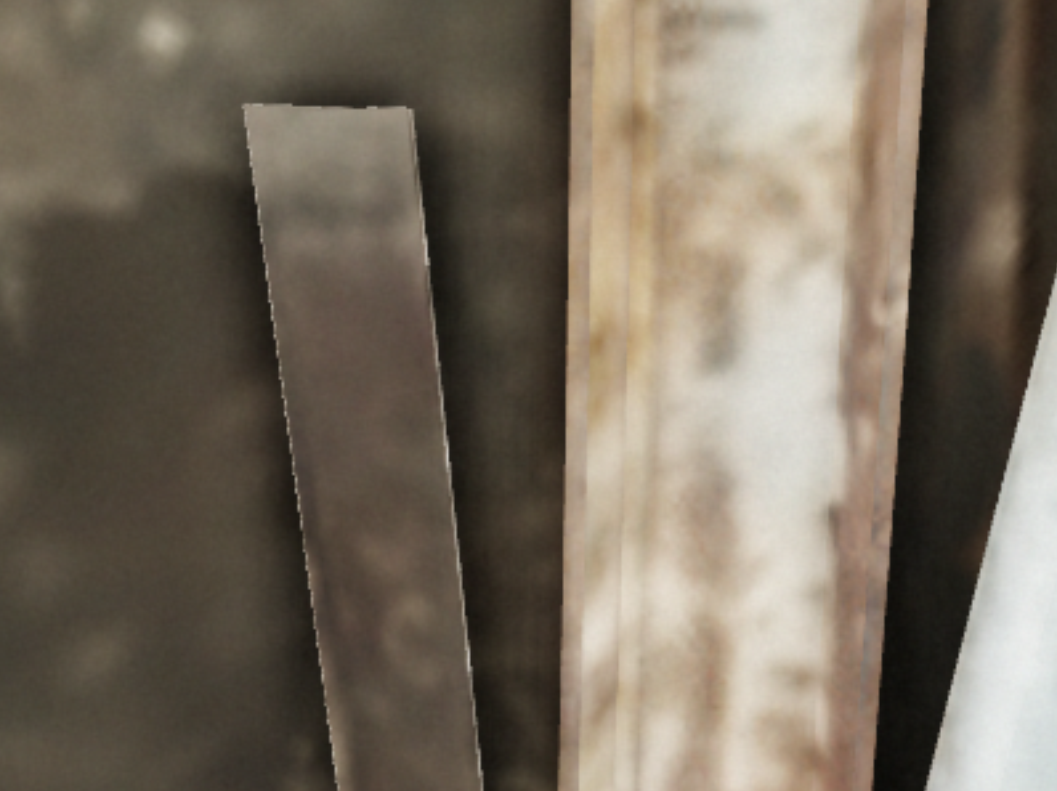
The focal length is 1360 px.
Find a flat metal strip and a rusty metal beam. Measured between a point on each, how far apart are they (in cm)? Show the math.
Flat metal strip: at (341, 208), depth ≈ 16.8 cm
Rusty metal beam: at (729, 648), depth ≈ 18.5 cm
Gap across the image ≈ 7.3 cm
Depth gap = 18.5 - 16.8 = 1.7 cm
Straight-line distance = sqrt(gap across the image^2 + depth gap^2) = sqrt(7.3^2 + 1.7^2) = 7.5 cm
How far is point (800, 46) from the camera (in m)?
0.168
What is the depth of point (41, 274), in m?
0.175
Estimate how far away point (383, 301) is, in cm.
17.0
